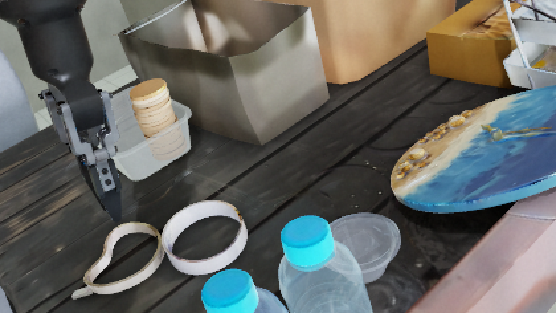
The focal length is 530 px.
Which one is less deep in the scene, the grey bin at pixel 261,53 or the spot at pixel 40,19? Looking at the grey bin at pixel 261,53 and the spot at pixel 40,19, the camera sits closer to the spot at pixel 40,19.
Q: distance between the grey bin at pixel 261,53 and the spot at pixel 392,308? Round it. The distance of the grey bin at pixel 261,53 from the spot at pixel 392,308 is about 31 centimeters.
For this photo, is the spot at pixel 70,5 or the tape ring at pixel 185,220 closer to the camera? When the spot at pixel 70,5 and the tape ring at pixel 185,220 are compared by distance to the camera, the closer is the spot at pixel 70,5.
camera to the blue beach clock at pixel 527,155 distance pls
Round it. The blue beach clock at pixel 527,155 is at a depth of 42 centimeters.
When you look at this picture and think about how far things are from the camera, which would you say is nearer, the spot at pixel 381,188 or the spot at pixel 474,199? Of the spot at pixel 474,199 and the spot at pixel 381,188, the one nearer the lens is the spot at pixel 474,199.
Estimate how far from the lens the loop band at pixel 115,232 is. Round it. The estimated depth of the loop band at pixel 115,232 from the camera is 57 centimeters.
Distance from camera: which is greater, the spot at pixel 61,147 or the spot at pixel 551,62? Depth comparison of the spot at pixel 61,147 and the spot at pixel 551,62: the farther is the spot at pixel 61,147.
